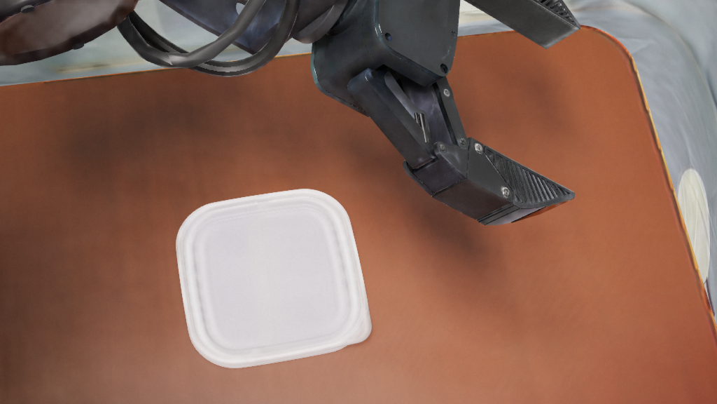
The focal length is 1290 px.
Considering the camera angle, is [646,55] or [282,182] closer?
[282,182]

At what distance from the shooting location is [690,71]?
3.408 feet

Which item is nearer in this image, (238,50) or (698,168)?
(238,50)

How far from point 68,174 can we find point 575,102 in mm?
356

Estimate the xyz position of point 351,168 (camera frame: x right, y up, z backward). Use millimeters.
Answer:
(-5, 23, -885)

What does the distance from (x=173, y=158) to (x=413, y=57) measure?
321 millimetres

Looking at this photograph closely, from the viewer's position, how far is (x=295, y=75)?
91.8 cm

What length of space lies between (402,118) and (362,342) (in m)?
0.25

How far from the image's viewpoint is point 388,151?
0.89m

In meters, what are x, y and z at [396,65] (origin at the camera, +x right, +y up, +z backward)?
(0.018, 0.064, -0.607)

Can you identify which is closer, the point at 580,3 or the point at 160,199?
the point at 160,199

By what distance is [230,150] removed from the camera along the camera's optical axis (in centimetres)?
88.7

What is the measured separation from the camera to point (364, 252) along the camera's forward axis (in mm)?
855

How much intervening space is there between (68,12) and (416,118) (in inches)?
7.08

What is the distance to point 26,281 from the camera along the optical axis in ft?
2.74

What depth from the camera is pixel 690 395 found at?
32.18 inches

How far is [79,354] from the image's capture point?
81.4 centimetres

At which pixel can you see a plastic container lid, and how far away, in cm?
(288,294), 83.6 cm
